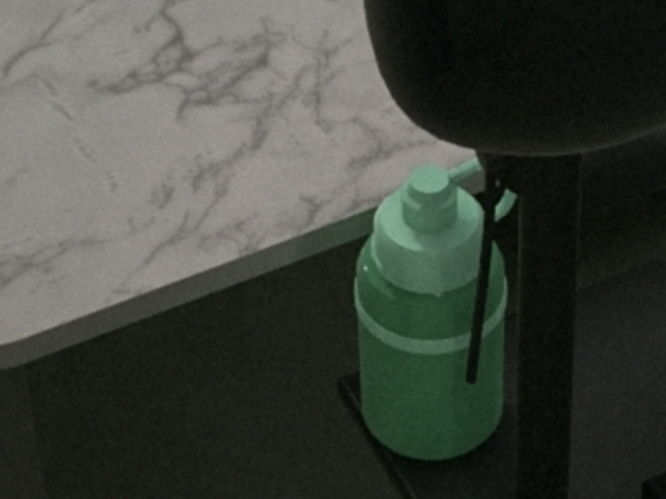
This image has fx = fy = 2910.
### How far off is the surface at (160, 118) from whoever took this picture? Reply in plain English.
By my estimate, the surface at (160, 118) is 1.8 metres from the camera.

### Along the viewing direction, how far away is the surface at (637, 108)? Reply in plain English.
The surface at (637, 108) lies at roughly 1.2 metres from the camera.

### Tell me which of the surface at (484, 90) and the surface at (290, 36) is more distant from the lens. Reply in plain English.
Between the surface at (484, 90) and the surface at (290, 36), the one lying at greater depth is the surface at (290, 36).

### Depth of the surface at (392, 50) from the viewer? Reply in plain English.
The surface at (392, 50) has a depth from the camera of 1.2 metres.

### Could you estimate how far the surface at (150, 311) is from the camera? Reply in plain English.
The range from the camera to the surface at (150, 311) is 1.7 metres.

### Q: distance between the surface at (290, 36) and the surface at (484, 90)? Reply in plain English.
Straight-line distance, the surface at (290, 36) to the surface at (484, 90): 0.7 metres.

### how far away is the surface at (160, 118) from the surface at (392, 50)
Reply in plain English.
distance from the surface at (392, 50) to the surface at (160, 118) is roughly 0.7 metres

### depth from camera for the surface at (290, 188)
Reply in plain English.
The depth of the surface at (290, 188) is 1.8 metres.

